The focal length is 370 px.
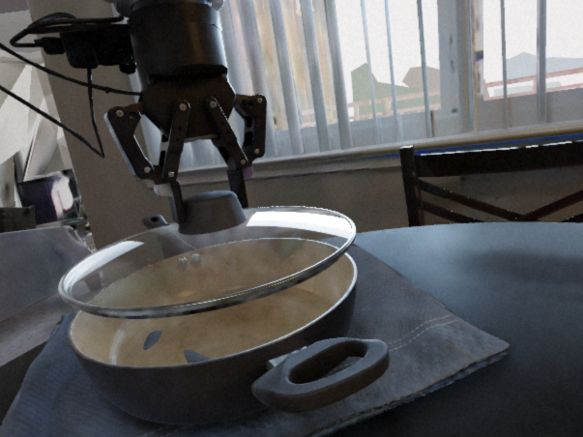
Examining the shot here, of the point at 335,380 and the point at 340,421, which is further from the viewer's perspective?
the point at 340,421

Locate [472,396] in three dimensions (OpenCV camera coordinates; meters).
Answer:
(0.135, 0.133, 0.277)

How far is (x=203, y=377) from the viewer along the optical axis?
239 millimetres

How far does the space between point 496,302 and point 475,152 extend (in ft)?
1.529

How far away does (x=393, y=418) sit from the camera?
268 mm

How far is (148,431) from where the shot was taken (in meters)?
0.281

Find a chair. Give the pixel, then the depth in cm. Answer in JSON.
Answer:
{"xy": [467, 160], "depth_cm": 78.1}

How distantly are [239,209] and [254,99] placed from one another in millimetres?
103

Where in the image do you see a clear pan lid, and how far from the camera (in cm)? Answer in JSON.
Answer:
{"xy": [231, 264], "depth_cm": 26.7}

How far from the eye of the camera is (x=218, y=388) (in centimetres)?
24.4

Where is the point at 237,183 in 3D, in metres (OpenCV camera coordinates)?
(-0.051, -0.033, 0.350)

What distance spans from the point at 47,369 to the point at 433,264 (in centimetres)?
47.4

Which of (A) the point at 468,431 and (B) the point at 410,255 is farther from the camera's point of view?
(B) the point at 410,255

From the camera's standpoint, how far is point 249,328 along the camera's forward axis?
397mm

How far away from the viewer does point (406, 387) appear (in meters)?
0.287

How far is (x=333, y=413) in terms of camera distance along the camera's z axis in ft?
0.886

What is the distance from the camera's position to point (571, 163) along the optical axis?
71.5cm

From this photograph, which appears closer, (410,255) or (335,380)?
(335,380)

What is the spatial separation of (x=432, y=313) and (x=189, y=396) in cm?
24.7
